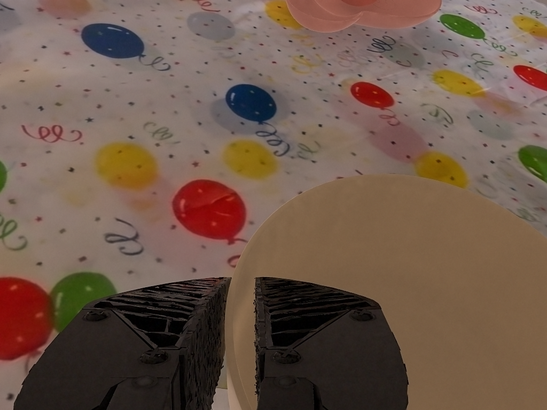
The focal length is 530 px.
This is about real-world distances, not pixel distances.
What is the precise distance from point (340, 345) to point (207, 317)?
0.112 feet

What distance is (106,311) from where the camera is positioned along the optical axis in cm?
11.2

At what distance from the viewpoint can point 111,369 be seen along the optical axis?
8.6 cm

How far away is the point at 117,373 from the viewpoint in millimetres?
85

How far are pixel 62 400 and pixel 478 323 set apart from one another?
0.520 feet

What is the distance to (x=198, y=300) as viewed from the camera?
0.390 ft

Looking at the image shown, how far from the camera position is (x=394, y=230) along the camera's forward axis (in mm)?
191

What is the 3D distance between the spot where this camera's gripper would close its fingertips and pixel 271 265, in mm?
16

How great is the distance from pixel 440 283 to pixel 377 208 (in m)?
0.043

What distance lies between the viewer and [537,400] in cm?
17.1

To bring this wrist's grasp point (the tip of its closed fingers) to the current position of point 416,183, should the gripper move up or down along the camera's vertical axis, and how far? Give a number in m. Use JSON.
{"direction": "up", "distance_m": 0.034}

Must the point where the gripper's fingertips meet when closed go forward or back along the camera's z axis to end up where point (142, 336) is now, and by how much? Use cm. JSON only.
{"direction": "back", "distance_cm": 6.4}

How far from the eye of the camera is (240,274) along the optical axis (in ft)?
0.468

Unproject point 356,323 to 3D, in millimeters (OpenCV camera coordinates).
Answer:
(16, 24, 105)

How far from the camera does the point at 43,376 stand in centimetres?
8.4

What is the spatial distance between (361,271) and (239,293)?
0.071 metres

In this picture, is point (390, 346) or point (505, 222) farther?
point (505, 222)

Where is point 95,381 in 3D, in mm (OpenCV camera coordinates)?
(-28, 27, 82)

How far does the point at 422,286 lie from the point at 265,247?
75mm

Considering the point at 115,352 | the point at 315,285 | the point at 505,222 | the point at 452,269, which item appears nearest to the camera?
the point at 115,352

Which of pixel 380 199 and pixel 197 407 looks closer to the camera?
pixel 197 407

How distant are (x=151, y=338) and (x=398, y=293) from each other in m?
0.126

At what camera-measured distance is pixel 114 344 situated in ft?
0.314

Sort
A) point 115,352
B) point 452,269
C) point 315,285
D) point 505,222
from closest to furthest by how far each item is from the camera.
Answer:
point 115,352, point 315,285, point 505,222, point 452,269

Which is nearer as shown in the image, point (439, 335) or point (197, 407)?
point (197, 407)

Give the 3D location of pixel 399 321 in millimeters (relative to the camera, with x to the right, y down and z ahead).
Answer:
(47, 43, 198)

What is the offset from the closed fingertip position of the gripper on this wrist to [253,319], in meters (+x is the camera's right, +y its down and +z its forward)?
(0.002, 0.012, 0.019)
